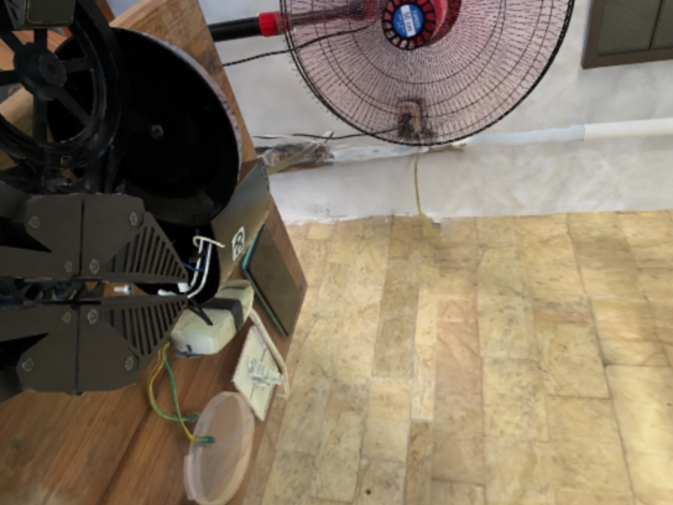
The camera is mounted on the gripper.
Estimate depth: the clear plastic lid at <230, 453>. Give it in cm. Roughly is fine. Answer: It's roughly 46 cm from the lens.
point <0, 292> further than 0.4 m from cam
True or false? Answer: False.
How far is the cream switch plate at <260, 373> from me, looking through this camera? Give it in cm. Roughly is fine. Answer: 54 cm or so.
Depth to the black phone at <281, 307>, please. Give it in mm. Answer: Looks like 637 mm.
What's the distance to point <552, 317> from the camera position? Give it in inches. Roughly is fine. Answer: 49 in, roughly.
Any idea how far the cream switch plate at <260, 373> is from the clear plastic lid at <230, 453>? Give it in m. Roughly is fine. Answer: About 0.10 m.
